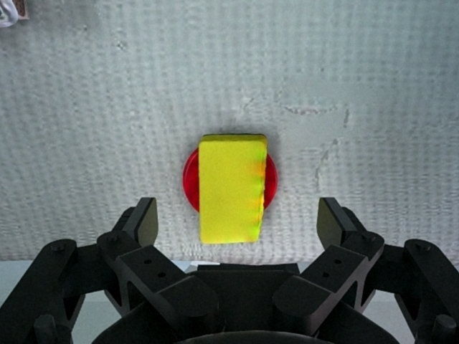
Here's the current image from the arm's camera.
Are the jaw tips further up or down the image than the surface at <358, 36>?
Down
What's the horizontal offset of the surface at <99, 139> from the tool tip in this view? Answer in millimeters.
Left by 136 mm
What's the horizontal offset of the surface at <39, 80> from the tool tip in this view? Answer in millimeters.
Left by 185 mm
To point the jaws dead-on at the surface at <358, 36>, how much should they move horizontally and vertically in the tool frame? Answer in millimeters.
Right by 113 mm and up by 93 mm
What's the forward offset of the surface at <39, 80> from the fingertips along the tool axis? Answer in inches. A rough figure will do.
7 in
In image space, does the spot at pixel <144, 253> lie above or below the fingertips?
Below
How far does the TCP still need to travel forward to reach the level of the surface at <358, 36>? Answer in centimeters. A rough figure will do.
17 cm
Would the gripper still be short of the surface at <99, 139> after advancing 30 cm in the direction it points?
No
